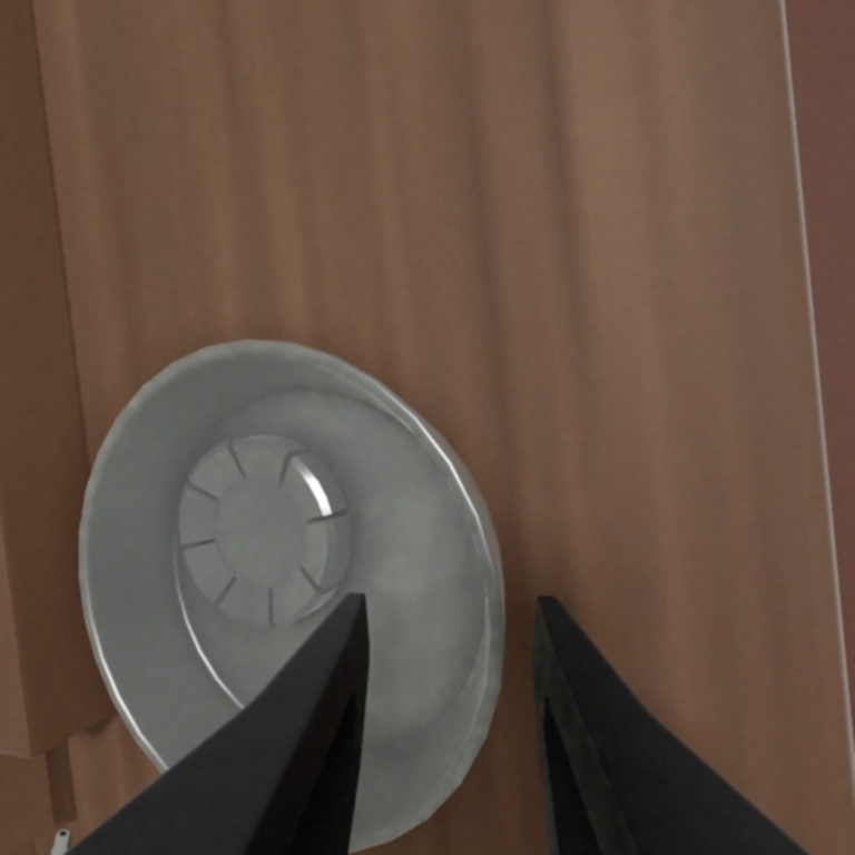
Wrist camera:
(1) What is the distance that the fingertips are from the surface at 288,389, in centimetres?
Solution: My estimate: 6.3 cm.
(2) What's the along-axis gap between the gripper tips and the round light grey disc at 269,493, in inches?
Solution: 1.4 in more.
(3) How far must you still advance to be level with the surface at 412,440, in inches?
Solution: Roughly 1.4 in.
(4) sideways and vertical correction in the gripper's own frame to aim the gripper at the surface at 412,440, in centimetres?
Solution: It's 0.8 cm to the left and 1.3 cm up in the gripper's frame.
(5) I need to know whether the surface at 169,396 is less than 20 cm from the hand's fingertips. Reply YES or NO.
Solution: YES
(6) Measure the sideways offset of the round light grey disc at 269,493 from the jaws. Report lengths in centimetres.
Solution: Roughly 3.9 cm to the left.
